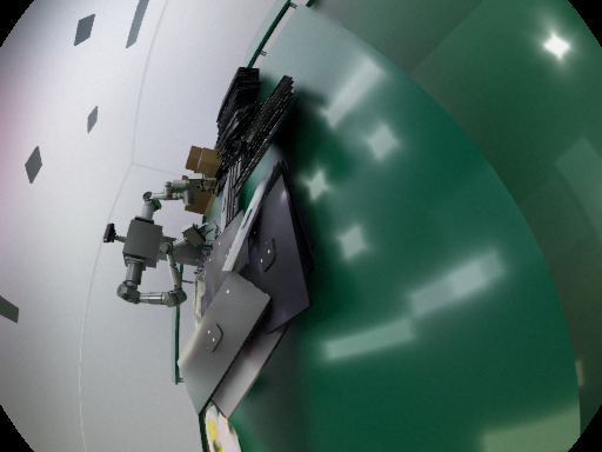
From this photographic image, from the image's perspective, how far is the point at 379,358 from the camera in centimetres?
33.3

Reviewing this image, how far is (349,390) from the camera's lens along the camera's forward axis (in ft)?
1.181

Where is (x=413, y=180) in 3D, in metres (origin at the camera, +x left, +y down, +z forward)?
(-0.182, -0.073, 0.357)

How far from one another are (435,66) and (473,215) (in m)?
1.470

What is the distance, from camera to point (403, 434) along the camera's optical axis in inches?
9.53

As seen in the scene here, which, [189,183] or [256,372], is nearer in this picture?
[256,372]

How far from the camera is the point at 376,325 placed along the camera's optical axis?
357 millimetres

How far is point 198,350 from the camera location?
58.9cm

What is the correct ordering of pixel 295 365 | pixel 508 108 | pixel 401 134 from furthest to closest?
pixel 508 108, pixel 295 365, pixel 401 134

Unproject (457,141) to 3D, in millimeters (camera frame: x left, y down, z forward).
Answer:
(-234, -125, 291)

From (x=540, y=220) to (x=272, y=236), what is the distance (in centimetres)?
100.0

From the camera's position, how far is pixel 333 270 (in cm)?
48.3

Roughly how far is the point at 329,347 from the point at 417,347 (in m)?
0.199

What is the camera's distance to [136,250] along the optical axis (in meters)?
1.367

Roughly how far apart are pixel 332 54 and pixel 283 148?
395mm

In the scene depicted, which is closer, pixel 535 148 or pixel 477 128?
pixel 535 148

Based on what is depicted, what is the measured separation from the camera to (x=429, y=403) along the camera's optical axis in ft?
0.769

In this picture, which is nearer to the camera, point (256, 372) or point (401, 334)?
point (401, 334)

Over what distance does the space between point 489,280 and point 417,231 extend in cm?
13.5

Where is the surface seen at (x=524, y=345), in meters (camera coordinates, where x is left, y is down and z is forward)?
(-0.248, 0.132, 0.160)

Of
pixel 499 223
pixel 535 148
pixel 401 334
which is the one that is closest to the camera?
pixel 499 223

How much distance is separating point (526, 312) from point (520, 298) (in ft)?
0.061

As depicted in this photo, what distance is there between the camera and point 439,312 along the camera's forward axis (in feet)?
0.894
